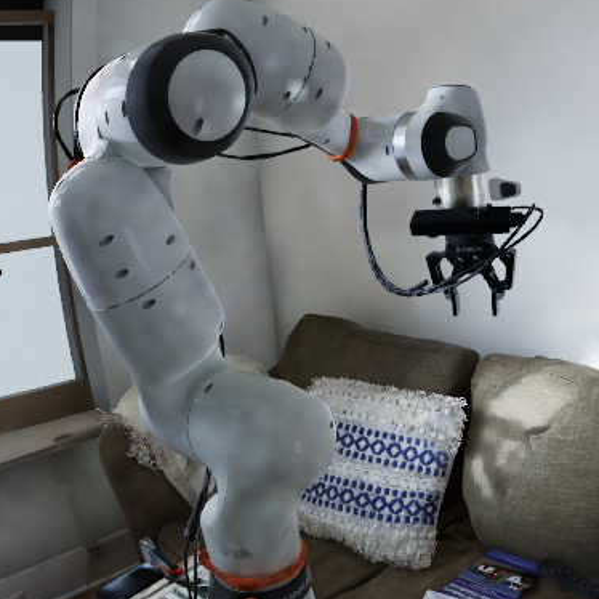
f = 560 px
**Can you see whether the cushion at (596,471) or the spot at pixel (176,575) is farther from the camera?**
cushion at (596,471)

**What's the range from the camera to the spot at pixel (316,373) in inches?**
67.0

**what is distance of the purple book at (498,585) to the camera
[inches]**
42.1

